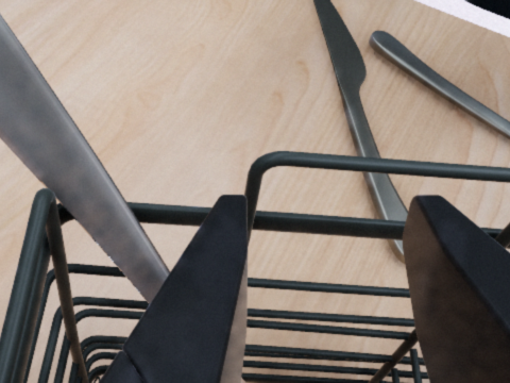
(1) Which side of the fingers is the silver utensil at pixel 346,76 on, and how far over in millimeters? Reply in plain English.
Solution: The left/right displacement of the silver utensil at pixel 346,76 relative to the tool tip is 50 millimeters to the right.
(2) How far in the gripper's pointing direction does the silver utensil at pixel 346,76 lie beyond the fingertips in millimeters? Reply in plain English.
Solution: Along the tool axis, the silver utensil at pixel 346,76 sits beyond the tool tip by 240 millimeters.
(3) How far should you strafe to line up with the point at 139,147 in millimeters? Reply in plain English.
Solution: To line the gripper up with the point at 139,147, it needs to move 66 millimeters to the left.
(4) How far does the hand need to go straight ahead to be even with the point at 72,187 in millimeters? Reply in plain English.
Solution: Along where the gripper points, the separation between its tips and the point at 72,187 is 19 millimeters.
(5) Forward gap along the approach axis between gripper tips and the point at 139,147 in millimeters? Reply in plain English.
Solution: For the fingertips to be even with the point at 139,147, the arm must advance 175 millimeters.
